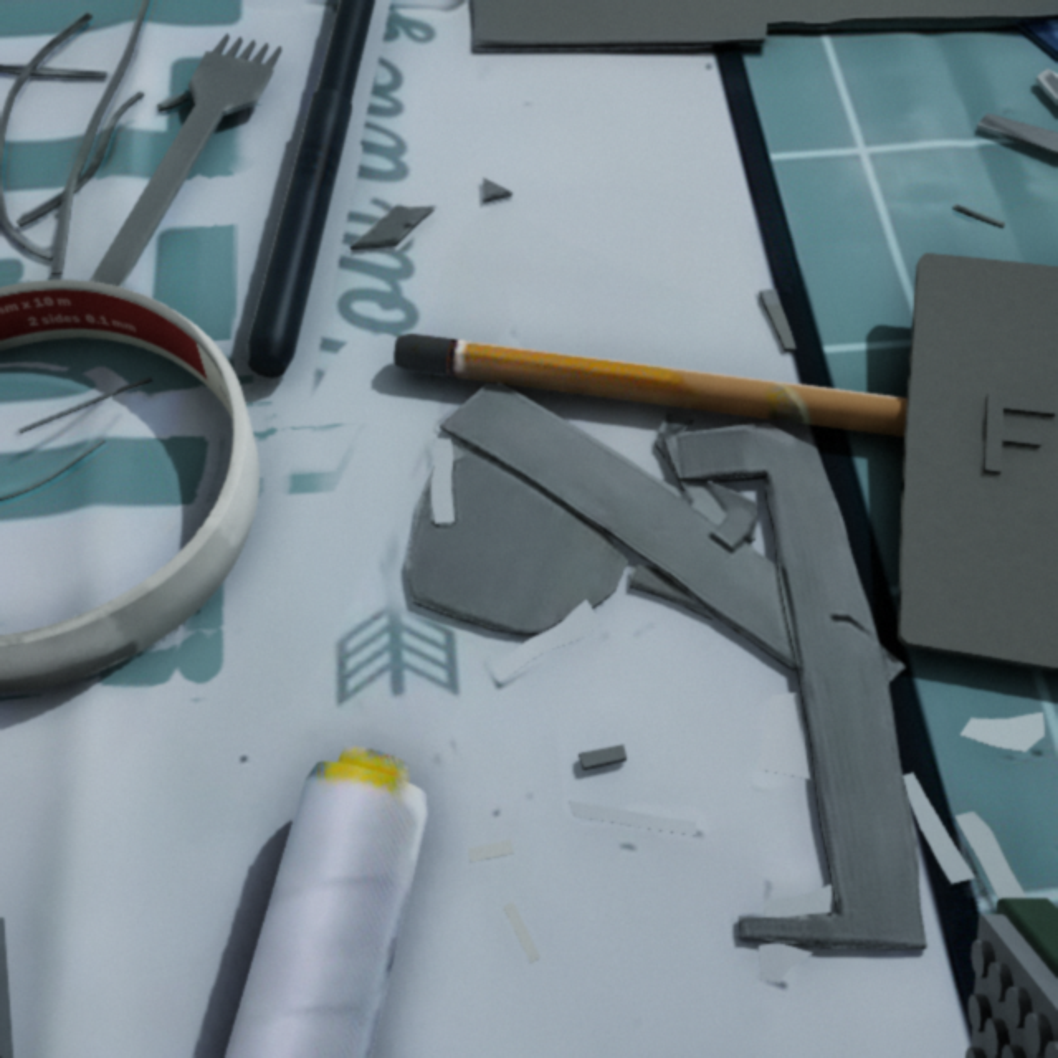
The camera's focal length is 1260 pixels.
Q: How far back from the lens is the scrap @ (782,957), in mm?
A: 208 mm
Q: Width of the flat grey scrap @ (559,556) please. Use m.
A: 0.04 m
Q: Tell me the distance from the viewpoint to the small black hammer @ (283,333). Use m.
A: 0.27 m
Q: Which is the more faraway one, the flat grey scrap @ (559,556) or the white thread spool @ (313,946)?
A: the flat grey scrap
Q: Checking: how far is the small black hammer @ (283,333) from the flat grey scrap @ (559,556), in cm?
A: 8 cm
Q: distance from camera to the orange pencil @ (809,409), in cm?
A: 26 cm
